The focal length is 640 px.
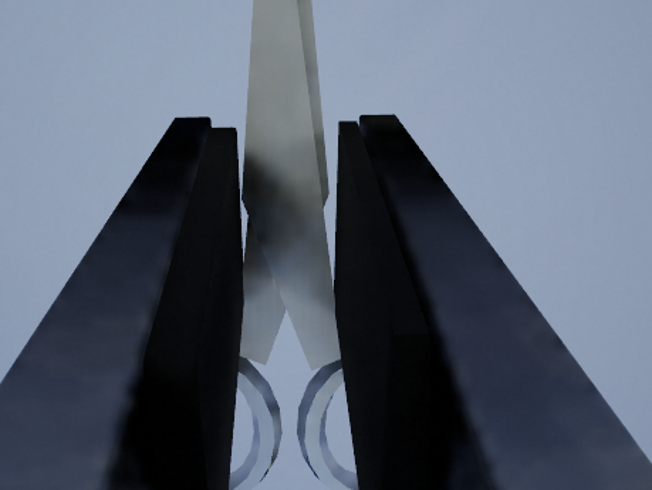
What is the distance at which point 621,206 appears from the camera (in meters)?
0.081

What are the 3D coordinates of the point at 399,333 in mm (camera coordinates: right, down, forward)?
(4, 5, 37)

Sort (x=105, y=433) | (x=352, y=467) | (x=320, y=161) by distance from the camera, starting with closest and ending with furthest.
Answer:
(x=105, y=433) < (x=320, y=161) < (x=352, y=467)

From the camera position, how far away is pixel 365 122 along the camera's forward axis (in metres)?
0.069

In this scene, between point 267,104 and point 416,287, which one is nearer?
point 416,287

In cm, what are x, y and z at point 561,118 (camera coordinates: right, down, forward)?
(2.7, -1.5, 7.5)

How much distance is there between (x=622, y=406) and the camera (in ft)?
0.321

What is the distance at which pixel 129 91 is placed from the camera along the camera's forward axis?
2.74 inches

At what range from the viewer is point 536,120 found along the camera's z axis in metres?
0.075

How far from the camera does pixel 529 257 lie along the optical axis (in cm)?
8.4

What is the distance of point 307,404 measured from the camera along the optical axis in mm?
87

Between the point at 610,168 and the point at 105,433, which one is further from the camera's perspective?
the point at 610,168

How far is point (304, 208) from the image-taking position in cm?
7.2

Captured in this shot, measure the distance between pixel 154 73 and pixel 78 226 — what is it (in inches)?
0.88

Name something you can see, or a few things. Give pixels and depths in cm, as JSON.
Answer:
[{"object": "silver scissors", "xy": [279, 284], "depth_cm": 7.7}]

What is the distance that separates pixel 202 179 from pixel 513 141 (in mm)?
38
